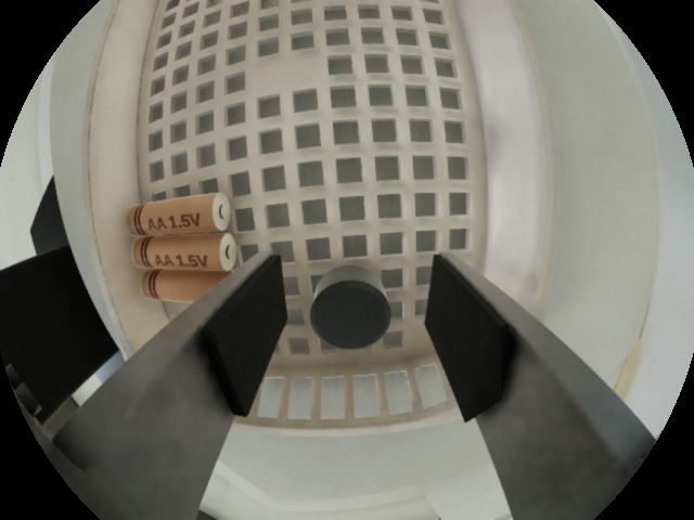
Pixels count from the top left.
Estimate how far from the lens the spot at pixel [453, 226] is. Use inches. That's 3.5 inches.
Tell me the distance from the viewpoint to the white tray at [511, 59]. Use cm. The white tray at [511, 59] sits about 5.1 centimeters away.
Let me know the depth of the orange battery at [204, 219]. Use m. Its depth is about 0.075 meters.
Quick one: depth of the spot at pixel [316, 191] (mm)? The depth is 86 millimeters.
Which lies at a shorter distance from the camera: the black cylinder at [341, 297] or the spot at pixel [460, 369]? The spot at pixel [460, 369], I think.
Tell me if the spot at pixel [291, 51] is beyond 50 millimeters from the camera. Yes
